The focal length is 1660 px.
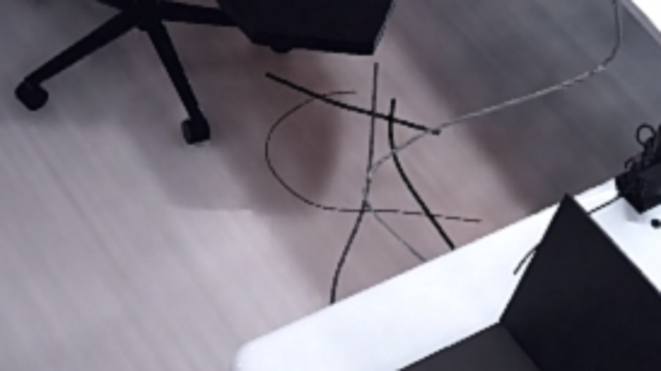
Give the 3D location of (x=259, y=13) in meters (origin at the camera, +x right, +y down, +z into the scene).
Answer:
(-0.130, -0.316, 3.062)

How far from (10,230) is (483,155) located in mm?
1012

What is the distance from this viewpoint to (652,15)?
9.303 feet

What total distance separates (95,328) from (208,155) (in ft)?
1.67

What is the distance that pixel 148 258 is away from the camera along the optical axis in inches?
130.83

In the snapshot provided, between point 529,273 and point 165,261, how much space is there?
1.22 m

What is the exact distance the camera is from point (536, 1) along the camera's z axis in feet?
13.06

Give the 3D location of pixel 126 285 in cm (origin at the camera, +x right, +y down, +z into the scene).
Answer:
(-39.5, 19.5, 327.3)

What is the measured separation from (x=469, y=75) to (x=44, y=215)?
102.2 cm

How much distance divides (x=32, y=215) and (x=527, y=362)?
1398 mm

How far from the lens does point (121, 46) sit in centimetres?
372.4

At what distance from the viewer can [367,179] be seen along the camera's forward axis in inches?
137.14

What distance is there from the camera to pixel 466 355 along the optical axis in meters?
2.28

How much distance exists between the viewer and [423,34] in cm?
385.7

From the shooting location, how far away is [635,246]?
2.48 meters

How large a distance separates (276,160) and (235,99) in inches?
7.70

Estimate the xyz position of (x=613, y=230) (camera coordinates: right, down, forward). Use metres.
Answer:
(0.430, 0.068, 2.498)

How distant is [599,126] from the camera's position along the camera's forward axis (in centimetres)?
371.1
